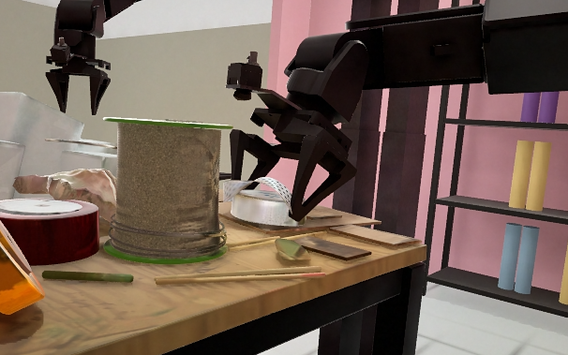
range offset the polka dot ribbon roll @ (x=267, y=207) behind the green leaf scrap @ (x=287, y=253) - 0.10 m.
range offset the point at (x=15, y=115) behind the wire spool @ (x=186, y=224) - 0.08 m.
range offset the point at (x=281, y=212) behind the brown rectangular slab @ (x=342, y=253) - 0.08 m.
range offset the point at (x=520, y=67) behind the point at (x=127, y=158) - 0.13 m.
